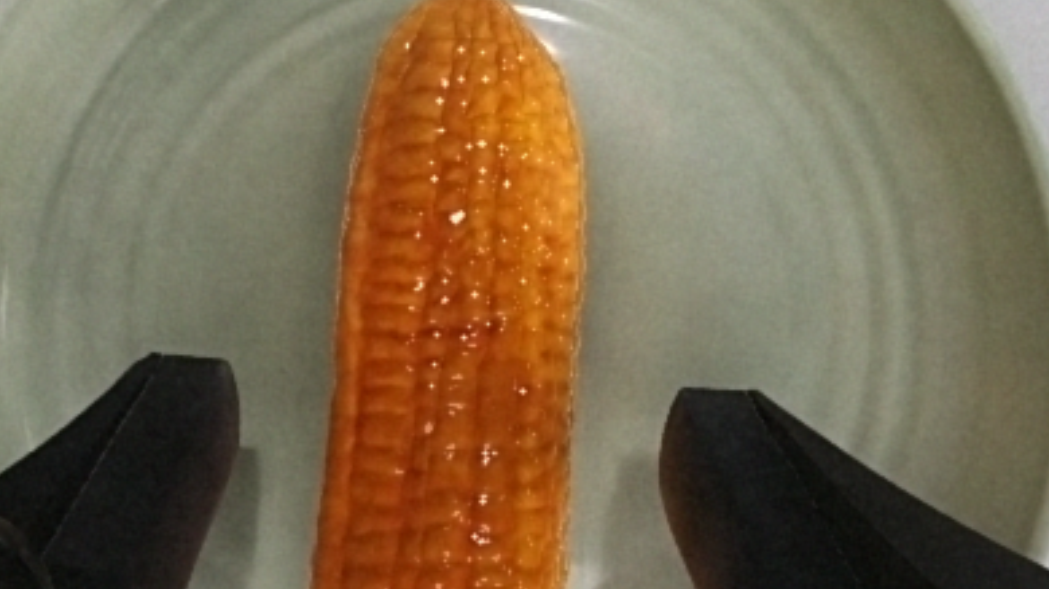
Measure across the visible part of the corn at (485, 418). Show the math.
True span ≈ 3.7 cm
Edge pixels: (331, 412), (575, 423)
Apparent span = √((575 - 331)² + (423 - 412)²) = 244 px
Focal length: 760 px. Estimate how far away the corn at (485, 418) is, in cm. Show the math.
Distance = focal length · true span / apparent span = 760 · 3.7 / 244 = 11.5 cm
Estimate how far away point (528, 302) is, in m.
0.11
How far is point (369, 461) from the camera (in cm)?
10.8
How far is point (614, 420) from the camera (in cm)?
14.2
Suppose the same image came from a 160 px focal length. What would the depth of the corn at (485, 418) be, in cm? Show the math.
Distance = focal length · true span / apparent span = 160 · 3.7 / 244 = 2.4 cm
